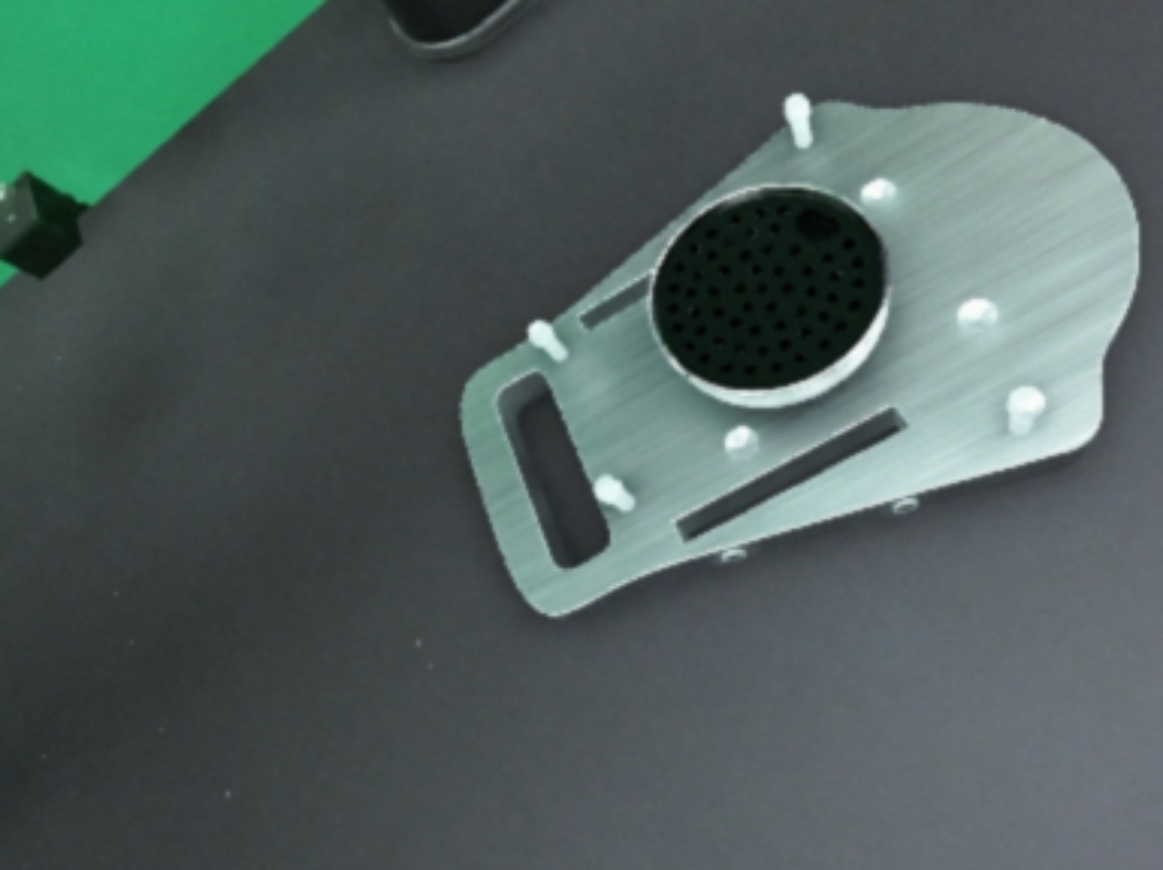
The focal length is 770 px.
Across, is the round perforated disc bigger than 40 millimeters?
yes
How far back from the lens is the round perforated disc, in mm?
297 millimeters
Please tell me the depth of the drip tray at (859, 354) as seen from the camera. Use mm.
265 millimeters
